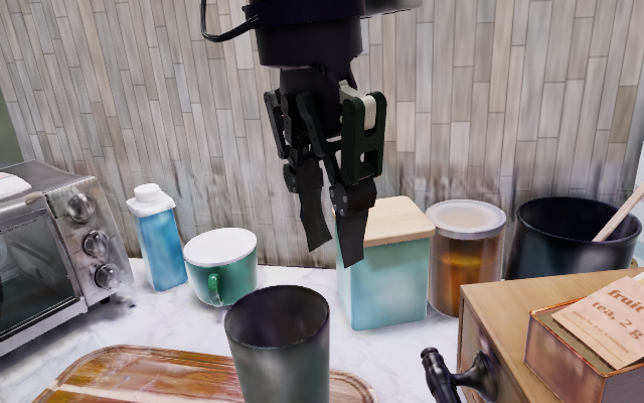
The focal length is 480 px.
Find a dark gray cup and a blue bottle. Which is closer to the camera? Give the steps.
Dark gray cup: pixel (281, 368), depth ~ 38.7 cm
Blue bottle: pixel (161, 259), depth ~ 76.9 cm
Comparison: 38.7 < 76.9
Closer to the camera: dark gray cup
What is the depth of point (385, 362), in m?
0.605
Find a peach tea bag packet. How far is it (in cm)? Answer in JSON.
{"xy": [611, 339], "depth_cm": 35.1}
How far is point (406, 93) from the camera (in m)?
0.680
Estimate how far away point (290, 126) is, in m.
0.365
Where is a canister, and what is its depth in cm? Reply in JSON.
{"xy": [380, 281], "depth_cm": 63.5}
